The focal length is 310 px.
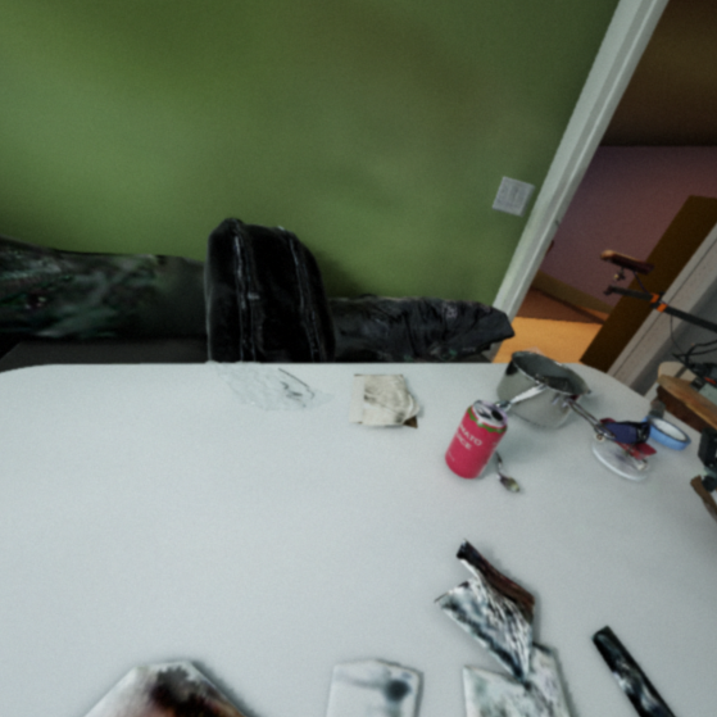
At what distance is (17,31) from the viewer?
0.698 meters

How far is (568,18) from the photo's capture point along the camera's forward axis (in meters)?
0.950

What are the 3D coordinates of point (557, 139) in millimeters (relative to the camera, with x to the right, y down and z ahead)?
(801, -882, 1157)

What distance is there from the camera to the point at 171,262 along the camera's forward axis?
0.924 metres

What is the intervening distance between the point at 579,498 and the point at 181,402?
69.0 centimetres

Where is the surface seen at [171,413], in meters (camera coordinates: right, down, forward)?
(-0.287, 0.083, 0.503)

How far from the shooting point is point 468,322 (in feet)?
4.251

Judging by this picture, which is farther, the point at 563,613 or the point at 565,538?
the point at 565,538

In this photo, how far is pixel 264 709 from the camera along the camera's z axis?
10.48 inches

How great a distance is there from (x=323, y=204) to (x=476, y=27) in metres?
0.706

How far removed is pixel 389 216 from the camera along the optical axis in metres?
1.137

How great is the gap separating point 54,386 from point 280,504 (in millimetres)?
403

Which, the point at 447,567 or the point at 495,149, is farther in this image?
the point at 495,149

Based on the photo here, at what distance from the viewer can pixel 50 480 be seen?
1.273 ft

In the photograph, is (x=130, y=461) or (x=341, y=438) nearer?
(x=130, y=461)

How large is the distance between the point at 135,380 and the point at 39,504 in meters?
0.224

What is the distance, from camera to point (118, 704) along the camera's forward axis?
0.798 ft
